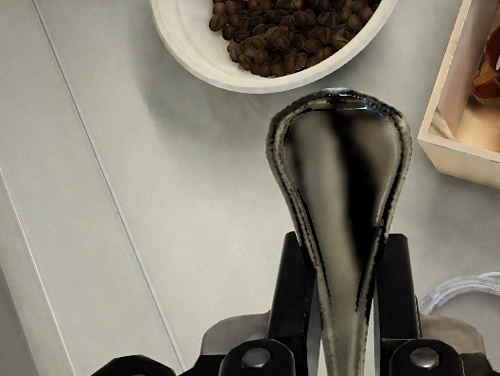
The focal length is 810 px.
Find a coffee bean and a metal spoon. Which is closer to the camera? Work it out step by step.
Coffee bean: at (243, 17), depth ≈ 49.3 cm
Metal spoon: at (356, 192), depth ≈ 14.3 cm
Compare the depths: 14.3 < 49.3
Closer: metal spoon
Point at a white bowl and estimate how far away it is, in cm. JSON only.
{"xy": [170, 19], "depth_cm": 46.2}
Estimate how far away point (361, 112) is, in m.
0.129
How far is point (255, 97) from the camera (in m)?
0.494
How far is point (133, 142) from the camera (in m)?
0.510
